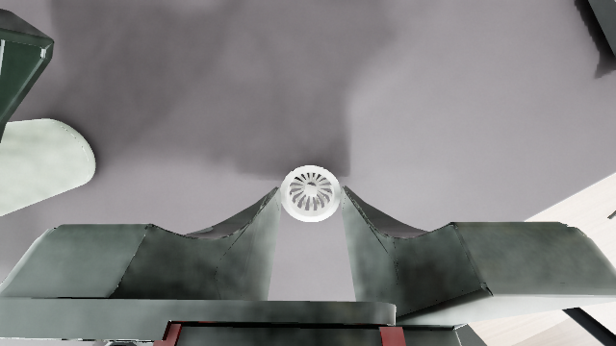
Would you say pixel column 304, row 72 sits under 29 cm away from the camera?
Answer: yep
Would you say pixel column 151, row 105 sits under 10 cm away from the camera?
Answer: nope
Would you say pixel column 295, row 256 sits under 50 cm away from the camera?
Answer: yep
Would you say pixel column 378, row 284 sits under 10 cm away from the camera?
Answer: yep
Would you say pixel column 372, row 289 sits under 10 cm away from the camera?
Answer: yep
Would you say pixel column 501, row 169 sits under 26 cm away from the camera?
Answer: yep
Check whether the distance from the camera to pixel column 141, row 167 exceeds 10 cm.
Answer: yep
